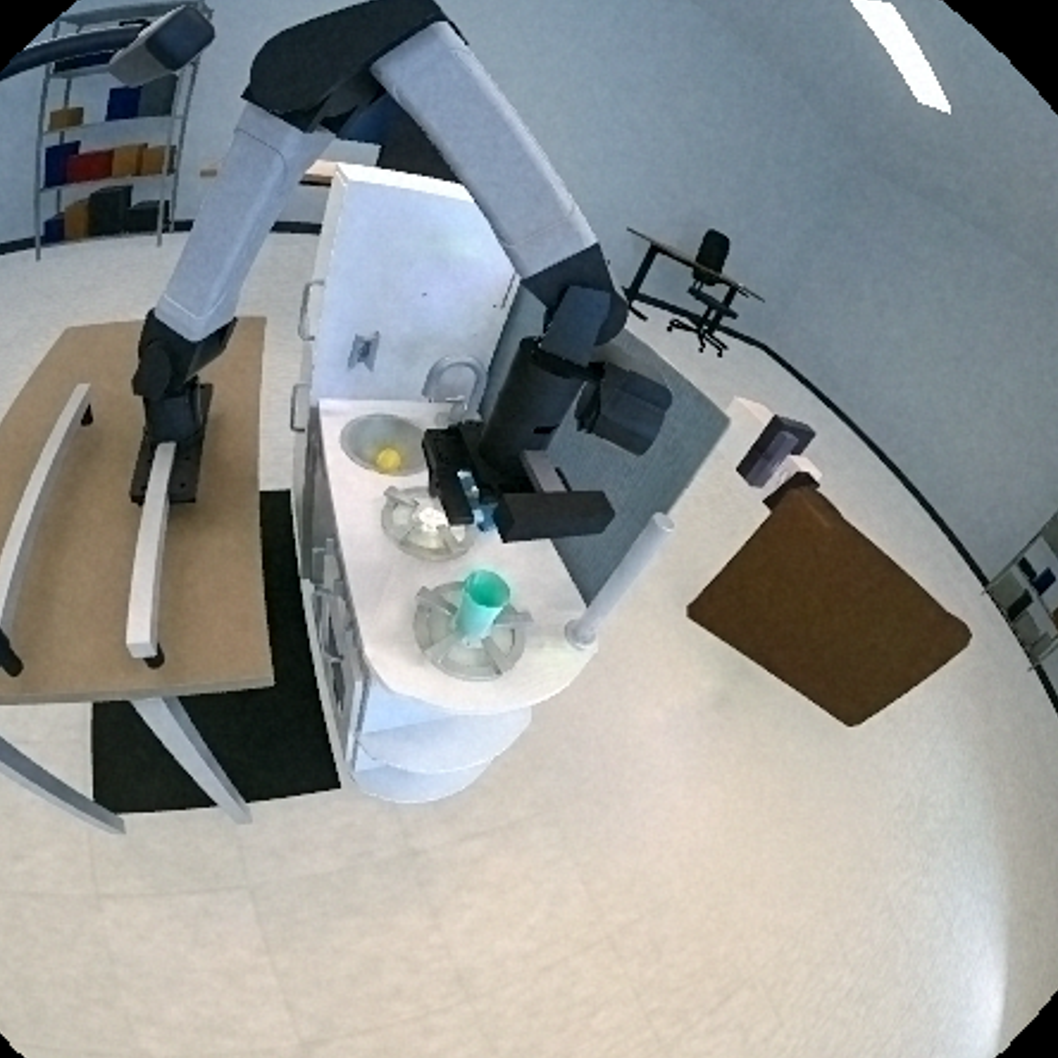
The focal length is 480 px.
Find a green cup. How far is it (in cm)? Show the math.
Pixel: (477, 596)
Edge pixels: (457, 629), (497, 575)
Span in pixels = √((497 - 457)² + (629 - 575)²) = 67 px
Real span ≈ 7.3 cm
Distance = focal length · real span / span in pixels = 480 · 7.3 / 67 = 52.3 cm
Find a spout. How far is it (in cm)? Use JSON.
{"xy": [480, 380], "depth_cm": 69.8}
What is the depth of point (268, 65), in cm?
15.8
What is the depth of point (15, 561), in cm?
24.6
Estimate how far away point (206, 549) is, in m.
0.388
